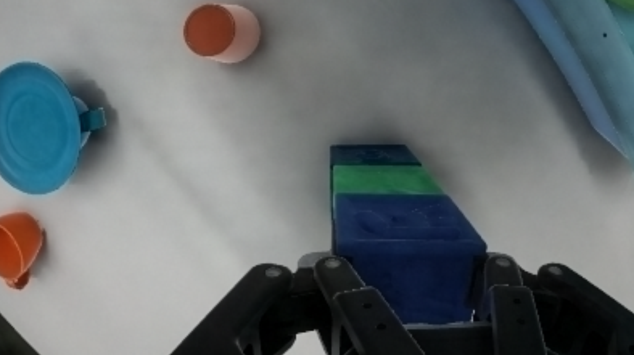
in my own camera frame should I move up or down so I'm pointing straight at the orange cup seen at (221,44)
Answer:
Up
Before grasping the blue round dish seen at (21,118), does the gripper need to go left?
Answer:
Yes
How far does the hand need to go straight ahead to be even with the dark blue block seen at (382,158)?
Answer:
Roughly 84 millimeters
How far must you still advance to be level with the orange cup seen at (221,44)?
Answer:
Roughly 70 millimeters
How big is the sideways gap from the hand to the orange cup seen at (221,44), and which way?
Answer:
89 millimeters left
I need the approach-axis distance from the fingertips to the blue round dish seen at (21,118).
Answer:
Roughly 76 millimeters
